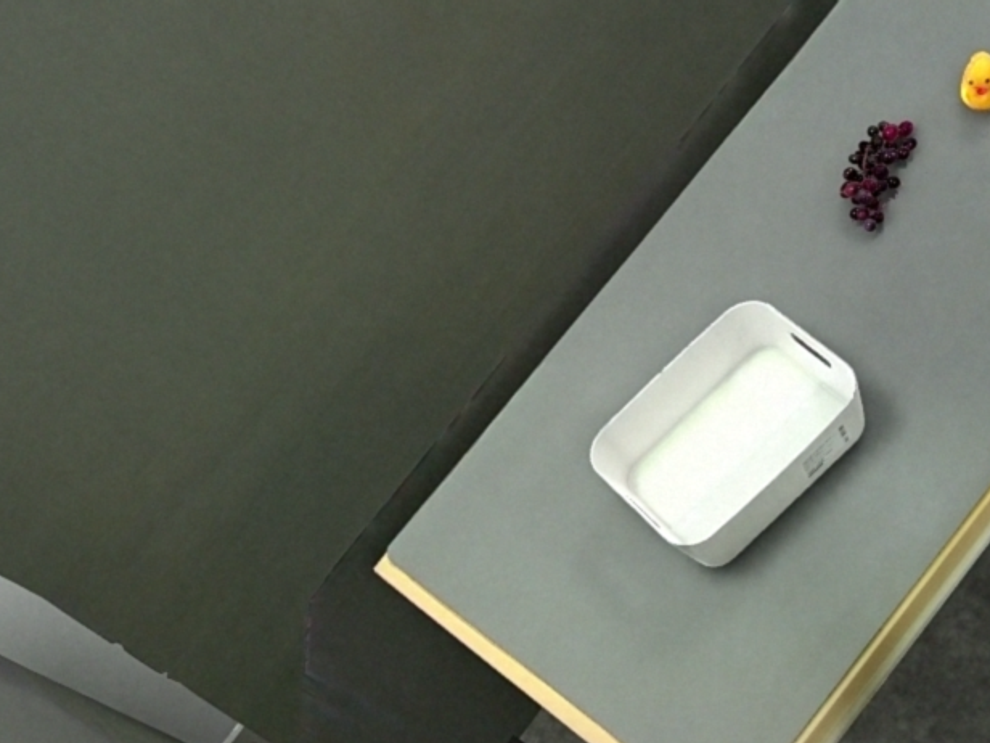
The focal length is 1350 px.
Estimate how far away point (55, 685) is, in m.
1.800
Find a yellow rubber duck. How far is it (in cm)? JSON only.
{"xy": [987, 90], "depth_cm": 170.5}
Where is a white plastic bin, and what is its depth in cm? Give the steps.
Position in the image: (669, 460)
Edge pixels: (644, 519), (821, 342)
Size in pixels = √((821 - 644)² + (519 - 342)²) = 250 px
Real size ≈ 29.4 cm
Depth = focal length × real size / size in pixels = 1350 × 29.4 / 250 = 158.8 cm
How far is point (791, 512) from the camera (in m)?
1.581
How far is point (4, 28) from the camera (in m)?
1.312
